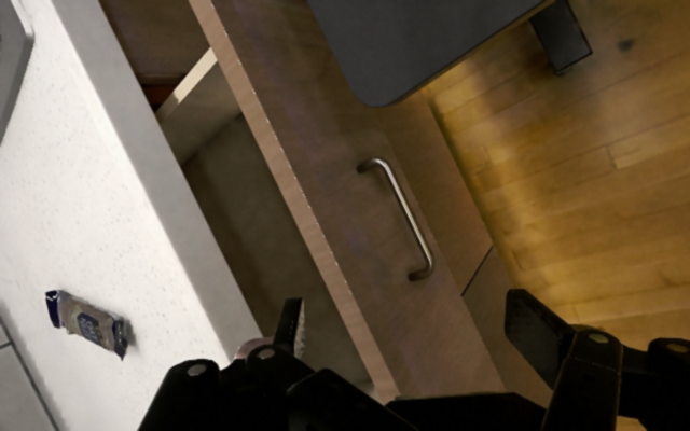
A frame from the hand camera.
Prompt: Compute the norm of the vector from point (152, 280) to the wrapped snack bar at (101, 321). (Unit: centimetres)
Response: 10.0 centimetres

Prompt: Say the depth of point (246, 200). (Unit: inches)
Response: 18.3 inches

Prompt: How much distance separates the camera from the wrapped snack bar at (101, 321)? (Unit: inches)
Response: 14.1 inches

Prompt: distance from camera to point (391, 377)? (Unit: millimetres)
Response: 255 millimetres

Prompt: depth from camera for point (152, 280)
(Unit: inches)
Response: 12.2 inches

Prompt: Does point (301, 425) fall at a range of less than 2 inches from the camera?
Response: No

